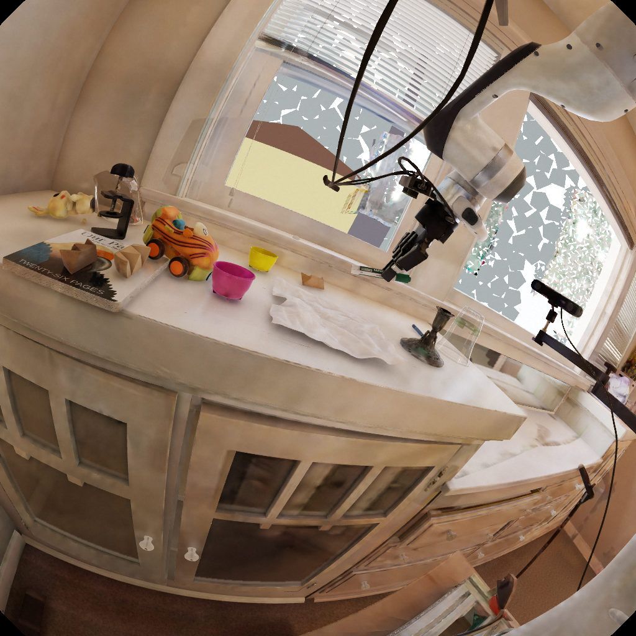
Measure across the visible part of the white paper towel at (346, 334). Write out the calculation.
Physical span ~ 18.9 cm
Opposite edges: (283, 303), (404, 362)
Span in the image = sqrt((404 - 283)**2 + (362 - 303)**2) = 135 px
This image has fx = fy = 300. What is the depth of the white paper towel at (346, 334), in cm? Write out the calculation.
Distance from the camera = focal length * physical span / span in the image = 300 * 18.9 / 135 = 42.0 cm
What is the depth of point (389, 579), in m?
0.802
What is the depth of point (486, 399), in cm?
44.5
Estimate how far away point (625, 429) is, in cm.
86.0
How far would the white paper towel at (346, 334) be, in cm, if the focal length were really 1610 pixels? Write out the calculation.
Distance from the camera = focal length * physical span / span in the image = 1610 * 18.9 / 135 = 225.4 cm
